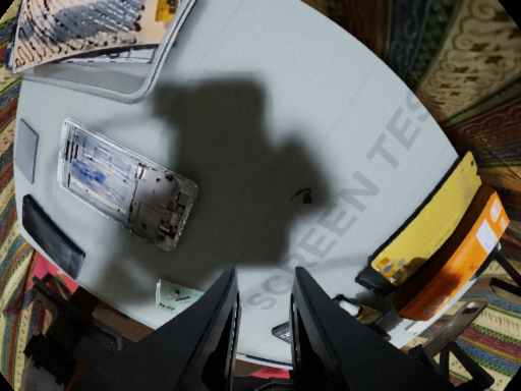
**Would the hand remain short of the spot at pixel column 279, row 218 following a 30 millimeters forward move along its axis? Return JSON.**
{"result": true}

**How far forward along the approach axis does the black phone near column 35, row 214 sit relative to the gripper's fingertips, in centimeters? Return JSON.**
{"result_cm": 5}

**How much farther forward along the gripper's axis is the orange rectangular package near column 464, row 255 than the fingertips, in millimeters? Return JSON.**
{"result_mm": 39}

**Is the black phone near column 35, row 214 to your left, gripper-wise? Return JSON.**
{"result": true}

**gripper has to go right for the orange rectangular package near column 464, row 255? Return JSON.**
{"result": true}

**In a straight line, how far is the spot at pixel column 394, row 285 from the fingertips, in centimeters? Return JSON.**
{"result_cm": 18}

